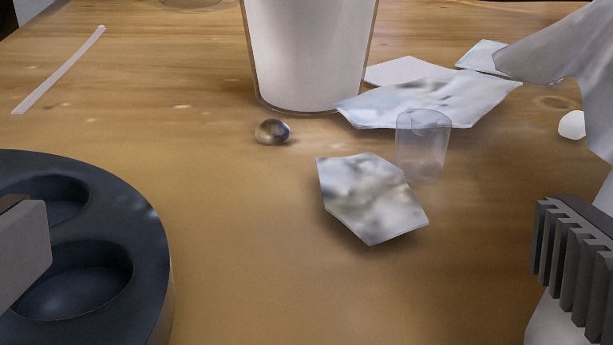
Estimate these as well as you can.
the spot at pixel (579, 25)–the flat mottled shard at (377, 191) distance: 10 cm.
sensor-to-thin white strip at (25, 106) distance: 32 cm.
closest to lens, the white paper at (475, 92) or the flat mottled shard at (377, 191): The flat mottled shard.
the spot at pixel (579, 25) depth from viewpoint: 22 cm.
